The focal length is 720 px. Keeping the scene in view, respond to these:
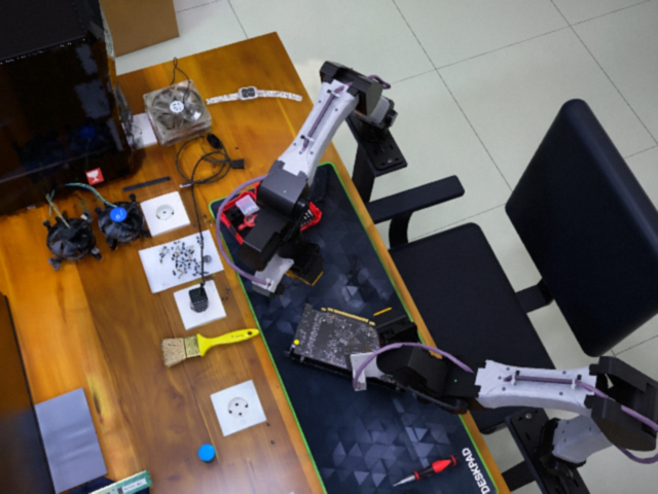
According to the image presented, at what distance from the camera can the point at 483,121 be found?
263.5 cm

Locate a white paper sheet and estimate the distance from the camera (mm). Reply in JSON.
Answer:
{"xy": [153, 271], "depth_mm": 1494}

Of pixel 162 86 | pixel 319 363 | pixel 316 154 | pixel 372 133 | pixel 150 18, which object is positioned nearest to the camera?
pixel 316 154

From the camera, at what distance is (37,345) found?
1.413 metres

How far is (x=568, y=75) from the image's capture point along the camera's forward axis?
2.756 metres

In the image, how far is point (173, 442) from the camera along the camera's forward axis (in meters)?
1.349

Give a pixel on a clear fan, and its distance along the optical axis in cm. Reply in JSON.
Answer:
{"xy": [157, 102], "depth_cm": 165.8}

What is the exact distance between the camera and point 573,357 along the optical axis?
88.92 inches

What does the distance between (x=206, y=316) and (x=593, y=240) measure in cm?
80.6

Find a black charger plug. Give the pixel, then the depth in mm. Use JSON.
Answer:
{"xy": [198, 300], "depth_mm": 1419}

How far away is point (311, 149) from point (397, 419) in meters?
0.551

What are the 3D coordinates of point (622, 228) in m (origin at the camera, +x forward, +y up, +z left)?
(1.387, 0.034, -0.562)

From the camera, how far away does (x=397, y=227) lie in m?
1.842

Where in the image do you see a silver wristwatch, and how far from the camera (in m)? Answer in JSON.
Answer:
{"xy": [242, 95], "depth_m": 1.696}

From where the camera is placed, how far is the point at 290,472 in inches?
52.69

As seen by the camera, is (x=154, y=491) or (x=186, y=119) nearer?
(x=154, y=491)

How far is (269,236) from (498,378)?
0.431 metres

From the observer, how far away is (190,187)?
1.589m

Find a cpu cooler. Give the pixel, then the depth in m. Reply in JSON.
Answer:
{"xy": [73, 237], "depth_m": 1.460}

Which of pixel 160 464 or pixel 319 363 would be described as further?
pixel 319 363

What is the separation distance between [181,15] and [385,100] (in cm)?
155.0

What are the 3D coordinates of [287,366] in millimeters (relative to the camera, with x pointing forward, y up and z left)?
(1423, -235, 82)
